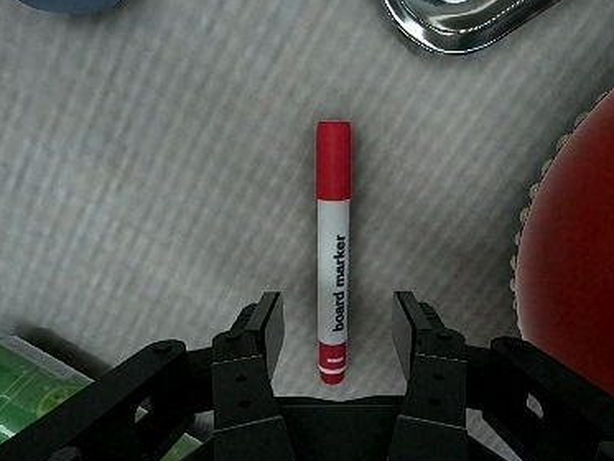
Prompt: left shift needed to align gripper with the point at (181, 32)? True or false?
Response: true

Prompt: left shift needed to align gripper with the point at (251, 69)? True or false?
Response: true

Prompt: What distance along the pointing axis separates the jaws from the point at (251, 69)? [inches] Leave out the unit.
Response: 2.5

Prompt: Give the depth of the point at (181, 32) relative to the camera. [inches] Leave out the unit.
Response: 7.0

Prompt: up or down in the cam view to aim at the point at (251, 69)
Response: up

